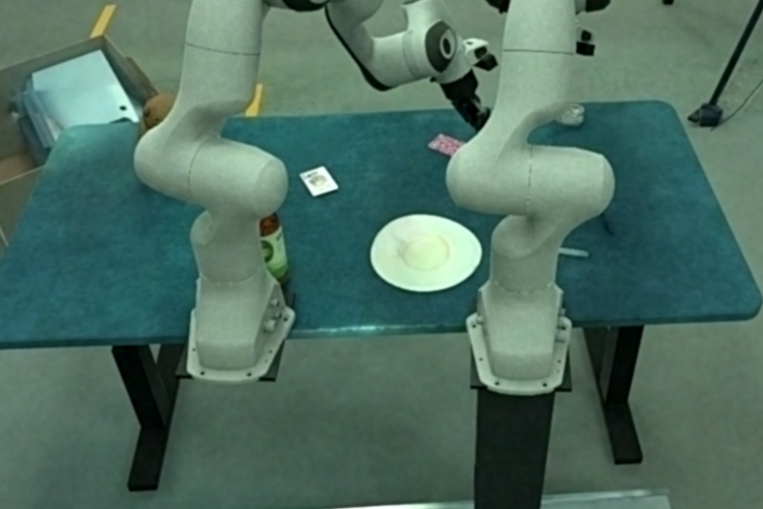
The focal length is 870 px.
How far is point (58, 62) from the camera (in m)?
3.09
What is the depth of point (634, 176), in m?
1.89
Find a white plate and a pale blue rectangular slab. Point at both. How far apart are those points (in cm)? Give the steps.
White plate: at (409, 262), depth ≈ 168.5 cm
Pale blue rectangular slab: at (89, 79), depth ≈ 300.4 cm
Offset in the image plane ≈ 128.7 cm
Depth offset = 300.4 − 168.5 = 131.9 cm
Distance = √(offset in the image plane² + depth offset²) = √(128.7² + 131.9²) = 184.3 cm
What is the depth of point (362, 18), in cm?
148.3
